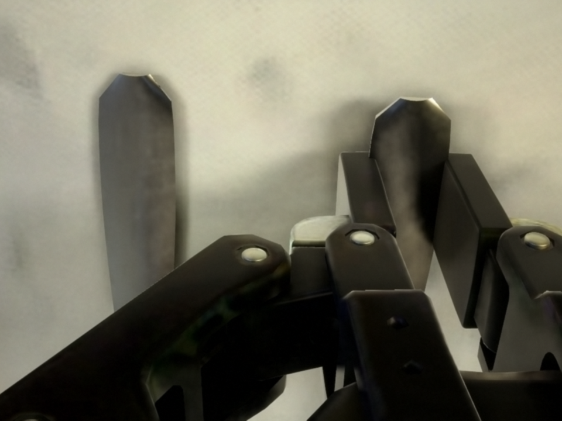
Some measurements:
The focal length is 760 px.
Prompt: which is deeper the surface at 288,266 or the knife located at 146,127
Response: The knife located at 146,127.

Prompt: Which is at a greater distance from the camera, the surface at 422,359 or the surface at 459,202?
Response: The surface at 459,202.

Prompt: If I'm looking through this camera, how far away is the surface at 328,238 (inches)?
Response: 5.0 inches.

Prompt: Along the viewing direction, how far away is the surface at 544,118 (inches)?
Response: 6.8 inches.

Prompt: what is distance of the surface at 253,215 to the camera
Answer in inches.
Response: 7.3 inches.

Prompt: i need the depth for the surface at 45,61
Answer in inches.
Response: 6.5 inches.

